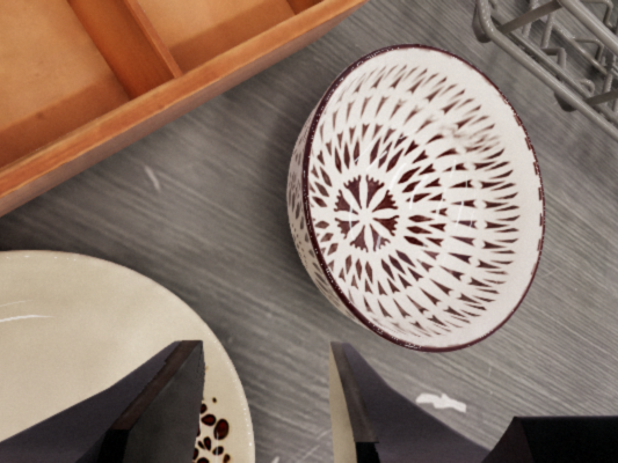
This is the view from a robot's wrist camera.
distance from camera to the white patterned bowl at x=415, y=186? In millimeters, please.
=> I'd estimate 272 mm.
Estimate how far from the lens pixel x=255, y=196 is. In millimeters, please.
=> It's about 252 mm away.
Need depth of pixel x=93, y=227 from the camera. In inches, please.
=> Roughly 8.6 in from the viewpoint.
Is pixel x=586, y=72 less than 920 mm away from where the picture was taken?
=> yep
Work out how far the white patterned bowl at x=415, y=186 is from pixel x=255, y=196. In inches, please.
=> It's about 2.9 in.
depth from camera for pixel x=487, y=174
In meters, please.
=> The camera is 0.264 m from pixel x=487, y=174.
